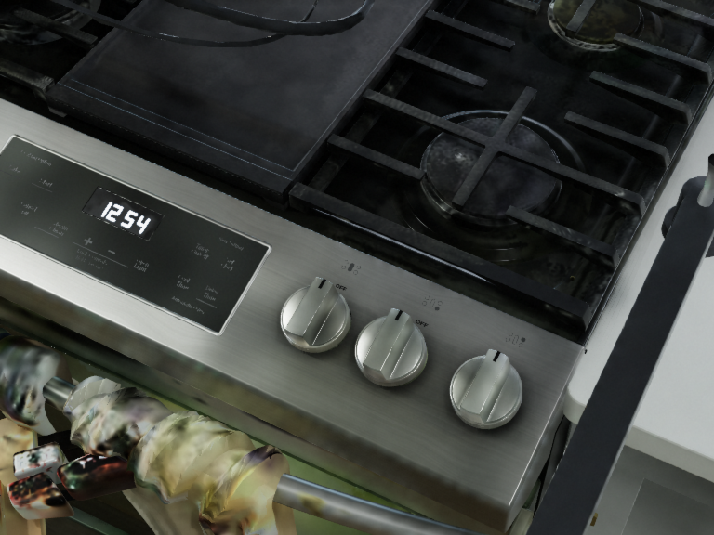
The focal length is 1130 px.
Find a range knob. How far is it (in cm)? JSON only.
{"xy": [306, 323], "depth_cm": 82.2}
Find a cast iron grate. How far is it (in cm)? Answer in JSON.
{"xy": [593, 251], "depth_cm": 88.0}
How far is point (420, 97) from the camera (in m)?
1.036
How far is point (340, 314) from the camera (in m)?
0.843
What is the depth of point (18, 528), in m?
0.947
